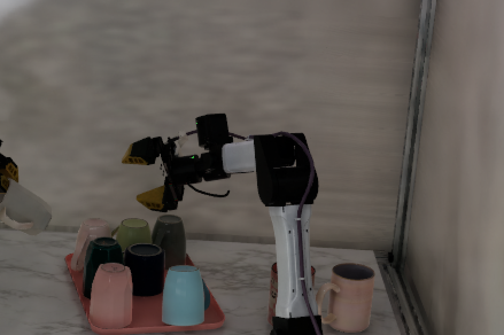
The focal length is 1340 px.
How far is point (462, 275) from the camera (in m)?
2.566
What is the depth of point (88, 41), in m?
2.948
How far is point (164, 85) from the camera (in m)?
2.989
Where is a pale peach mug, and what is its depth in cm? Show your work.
Position in the image: (358, 277)
Opposite edges: (340, 331), (348, 262)
Apparent size = √((348 − 340)² + (331 − 262)²) = 69 px
Real size ≈ 14.0 cm
Distance from the camera = focal length × real size / apparent size = 1340 × 14.0 / 69 = 271.9 cm
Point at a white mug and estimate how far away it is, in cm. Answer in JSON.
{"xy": [20, 209], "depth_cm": 262.5}
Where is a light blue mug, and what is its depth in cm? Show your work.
Position in the image: (184, 295)
Opposite edges: (185, 265), (185, 325)
Apparent size = 325 − 265 = 60 px
Real size ≈ 12.1 cm
Distance from the camera = focal length × real size / apparent size = 1340 × 12.1 / 60 = 270.2 cm
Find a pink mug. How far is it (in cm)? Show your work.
Position in the image: (105, 300)
Opposite edges: (90, 295), (131, 295)
Apparent size = 131 − 90 = 41 px
Real size ≈ 7.8 cm
Distance from the camera = focal length × real size / apparent size = 1340 × 7.8 / 41 = 254.9 cm
